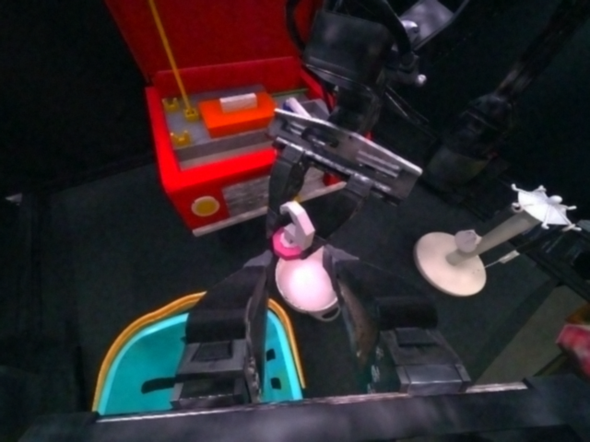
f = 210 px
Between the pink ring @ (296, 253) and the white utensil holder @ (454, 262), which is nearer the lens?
The pink ring.
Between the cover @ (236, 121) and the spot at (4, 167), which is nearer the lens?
The cover @ (236, 121).
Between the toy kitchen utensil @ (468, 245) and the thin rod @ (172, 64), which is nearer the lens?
The thin rod.
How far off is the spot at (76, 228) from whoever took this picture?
43.3cm.
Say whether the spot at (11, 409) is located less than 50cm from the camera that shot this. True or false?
True.
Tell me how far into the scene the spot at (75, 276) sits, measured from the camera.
37.9cm.
